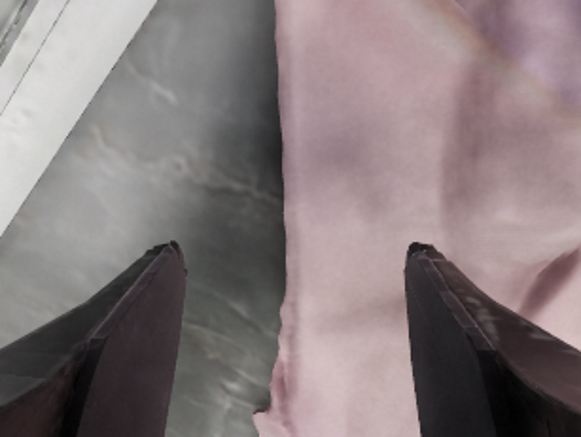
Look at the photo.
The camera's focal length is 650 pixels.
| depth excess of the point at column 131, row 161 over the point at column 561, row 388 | 93mm |
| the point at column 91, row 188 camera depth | 170mm |
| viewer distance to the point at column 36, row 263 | 179mm |
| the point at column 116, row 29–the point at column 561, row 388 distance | 142mm |
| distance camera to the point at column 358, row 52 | 150mm |
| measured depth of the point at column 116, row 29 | 171mm |
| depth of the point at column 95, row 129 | 164mm |
